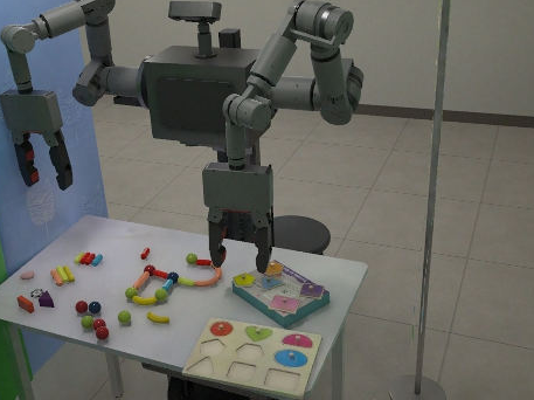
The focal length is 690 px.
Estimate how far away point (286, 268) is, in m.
1.956
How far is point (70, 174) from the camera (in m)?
2.055
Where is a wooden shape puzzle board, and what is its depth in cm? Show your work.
Pixel: (219, 366)
Opposite edges: (196, 343), (313, 367)
Size in the image = √((313 − 196)² + (367 − 343)²) = 119 px
True size ≈ 29.7 cm
Depth = focal length × true size / size in the image = 690 × 29.7 / 119 = 172.2 cm
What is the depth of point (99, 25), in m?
2.069
